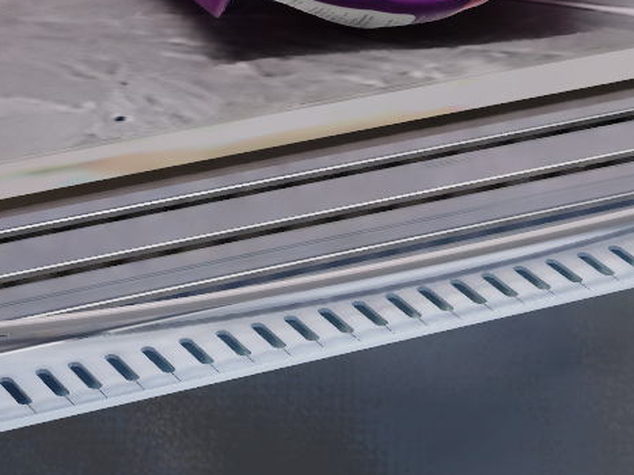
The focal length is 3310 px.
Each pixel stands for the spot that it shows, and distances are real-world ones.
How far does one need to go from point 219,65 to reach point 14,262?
6.41 inches

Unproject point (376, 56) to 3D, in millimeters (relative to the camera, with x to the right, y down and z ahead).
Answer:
(20, -62, 1134)

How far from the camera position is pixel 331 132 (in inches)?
43.30

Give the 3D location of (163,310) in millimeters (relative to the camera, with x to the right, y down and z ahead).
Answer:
(-43, 21, 942)

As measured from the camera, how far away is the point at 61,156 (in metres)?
1.056

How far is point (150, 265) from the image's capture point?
985mm

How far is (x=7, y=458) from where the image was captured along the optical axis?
87.2cm

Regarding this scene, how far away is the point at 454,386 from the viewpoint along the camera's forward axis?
0.911 meters

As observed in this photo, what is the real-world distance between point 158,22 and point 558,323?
268 mm

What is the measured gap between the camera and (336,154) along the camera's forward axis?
106.4 cm

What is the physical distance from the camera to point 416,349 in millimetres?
932

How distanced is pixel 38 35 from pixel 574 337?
28.7 centimetres

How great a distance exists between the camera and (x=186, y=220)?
39.97 inches

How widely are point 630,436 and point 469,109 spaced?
0.850 ft

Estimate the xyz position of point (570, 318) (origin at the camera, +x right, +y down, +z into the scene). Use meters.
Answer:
(0.073, 0.023, 0.950)

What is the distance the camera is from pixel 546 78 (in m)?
1.132

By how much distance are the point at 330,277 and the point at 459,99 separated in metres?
0.177
